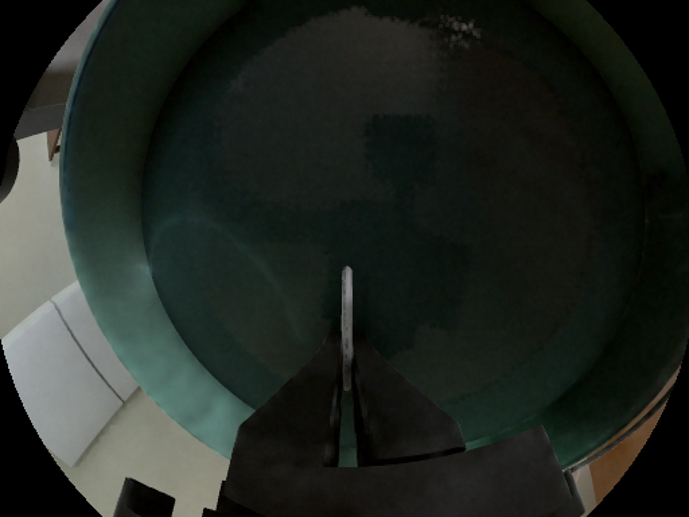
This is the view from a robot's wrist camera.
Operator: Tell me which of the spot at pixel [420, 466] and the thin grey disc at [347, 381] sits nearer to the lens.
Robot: spot at pixel [420, 466]
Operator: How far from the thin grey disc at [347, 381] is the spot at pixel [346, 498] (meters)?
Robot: 0.06
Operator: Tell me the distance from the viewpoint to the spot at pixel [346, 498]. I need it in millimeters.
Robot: 28
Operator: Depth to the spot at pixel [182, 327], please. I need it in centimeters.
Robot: 13
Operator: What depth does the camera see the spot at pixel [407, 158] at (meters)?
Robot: 0.06
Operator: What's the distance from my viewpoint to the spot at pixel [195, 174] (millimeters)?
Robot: 81
